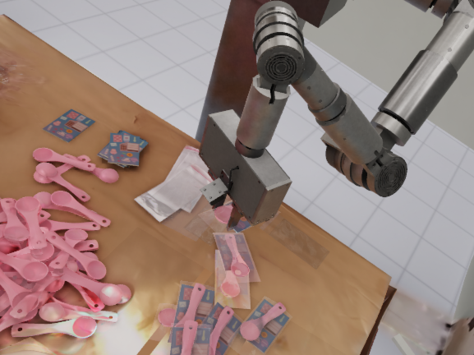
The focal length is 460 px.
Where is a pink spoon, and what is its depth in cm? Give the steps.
Pixel: (89, 263)
Edges: (51, 230), (103, 276)
Span in the image = √((103 − 51)² + (276 − 230)²) = 69 px
Actual span ≈ 11.5 cm
Depth = focal length × actual span / span in the image = 460 × 11.5 / 69 = 76.7 cm
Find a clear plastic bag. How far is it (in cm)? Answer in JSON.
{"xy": [182, 196], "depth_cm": 97.1}
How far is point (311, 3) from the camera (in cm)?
90.1
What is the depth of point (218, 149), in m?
0.659
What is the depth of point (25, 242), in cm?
76.8
